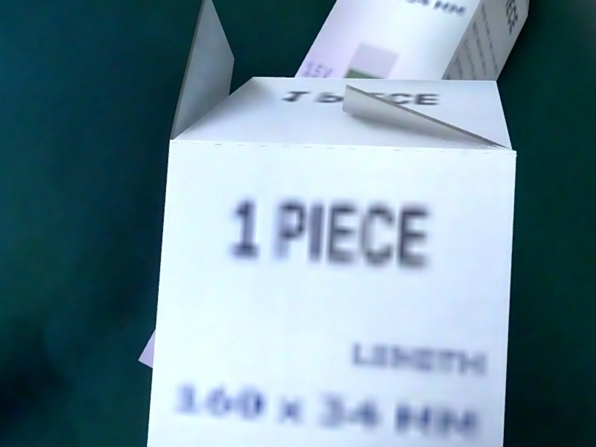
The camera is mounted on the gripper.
Say which is more distant from the camera: point (468, 137) or point (3, 346).
A: point (3, 346)
B: point (468, 137)
Answer:
A: point (3, 346)
nearer the camera? the white carton at pixel (362, 259) or point (60, 199)
A: point (60, 199)
B: the white carton at pixel (362, 259)
Answer:
B: the white carton at pixel (362, 259)
For this photo, is point (315, 263) or point (529, 280) closer to the camera?
A: point (315, 263)
B: point (529, 280)
Answer:
A: point (315, 263)
Estimate how far from the lens point (86, 100) is.
A: 19.6 cm
B: 30.0 cm
Answer:
B: 30.0 cm
Q: distance between point (468, 137) and the white carton at pixel (362, 259)?
A: 1.9 cm
B: 3.7 cm
Answer:
A: 1.9 cm
Distance of point (382, 365) from the lens?
A: 5.1 cm
B: 8.8 cm
Answer:
B: 8.8 cm
Not the pixel distance, the real one: how far is point (60, 199) from point (382, 365)?
A: 82.0 cm
B: 22.3 cm
C: 42.7 cm
D: 157.3 cm
Answer:
B: 22.3 cm
